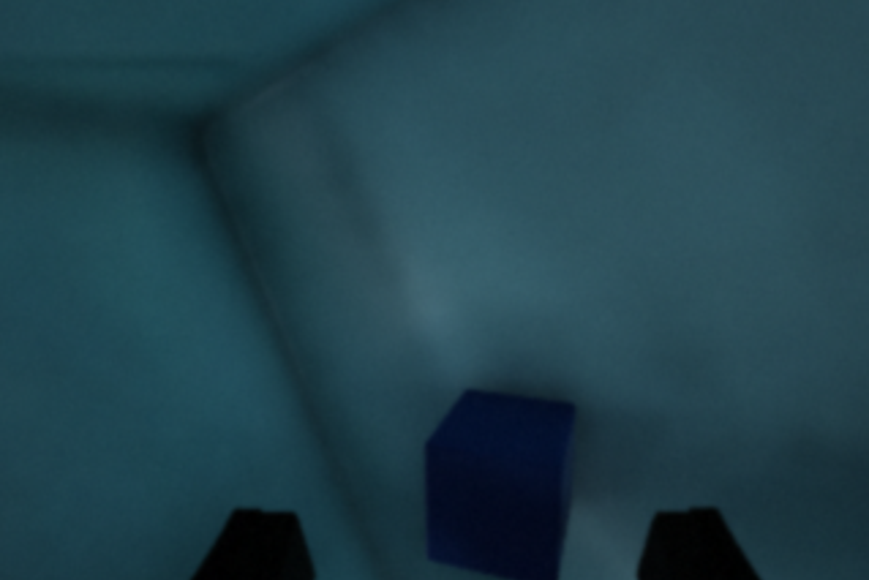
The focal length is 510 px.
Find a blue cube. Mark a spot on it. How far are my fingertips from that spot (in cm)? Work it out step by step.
Where the fingertips would meet: at (476, 507), depth ≈ 11.1 cm
Blue cube: at (516, 450), depth ≈ 12.0 cm
Forward = object depth - fingertip depth = 12.0 - 11.1 = 0.9 cm
Right of the fingertips ≈ 0.9 cm
Down from the fingertips ≈ -0.9 cm
Distance = sqrt(forward^2 + right^2 + down^2) = sqrt(0.9^2 + 0.9^2 + (-0.9)^2) = 1.6 cm
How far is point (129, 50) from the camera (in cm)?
11.7
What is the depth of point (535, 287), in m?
0.142
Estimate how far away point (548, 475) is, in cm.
11.5
